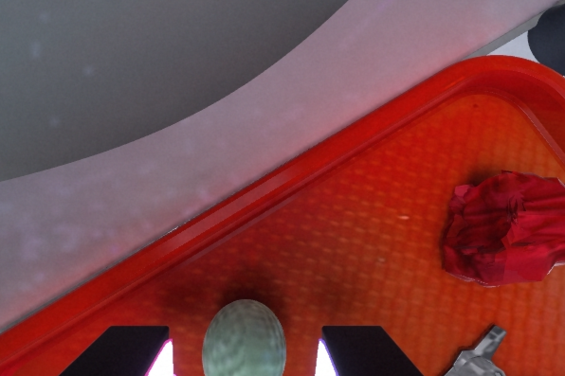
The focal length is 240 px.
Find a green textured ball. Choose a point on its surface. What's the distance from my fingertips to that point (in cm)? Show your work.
Where the fingertips would meet: pixel (243, 356), depth: about 10.1 cm
Green textured ball: pixel (244, 348), depth: about 10.1 cm
Forward = object depth - fingertip depth = 10.1 - 10.1 = 0.0 cm
Right of the fingertips: about 0.0 cm
Down from the fingertips: about -0.4 cm
Straight-line distance = sqrt(forward^2 + right^2 + down^2) = sqrt(0.0^2 + 0.0^2 + (-0.4)^2) = 0.4 cm
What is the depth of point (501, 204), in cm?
12.3
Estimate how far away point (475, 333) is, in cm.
13.7
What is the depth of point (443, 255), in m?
0.143
